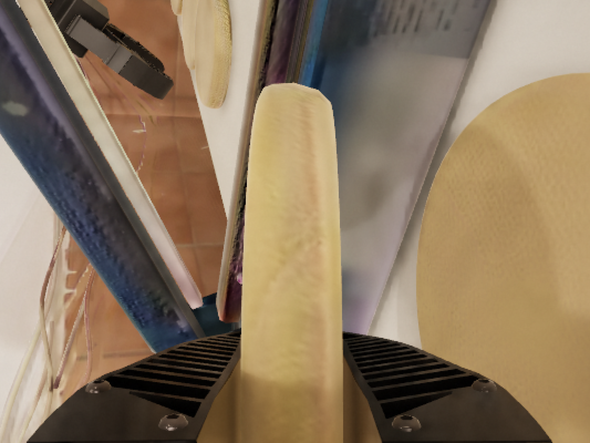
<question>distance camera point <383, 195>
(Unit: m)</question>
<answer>The depth is 0.28 meters.</answer>
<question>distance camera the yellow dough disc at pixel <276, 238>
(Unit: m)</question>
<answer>The depth is 0.11 meters.</answer>
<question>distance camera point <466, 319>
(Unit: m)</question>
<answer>The depth is 0.22 meters.</answer>
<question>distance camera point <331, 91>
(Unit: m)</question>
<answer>The depth is 0.24 meters.</answer>
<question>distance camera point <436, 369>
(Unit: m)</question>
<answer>The depth is 0.11 meters.</answer>
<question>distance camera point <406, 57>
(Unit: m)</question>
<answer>The depth is 0.24 meters.</answer>
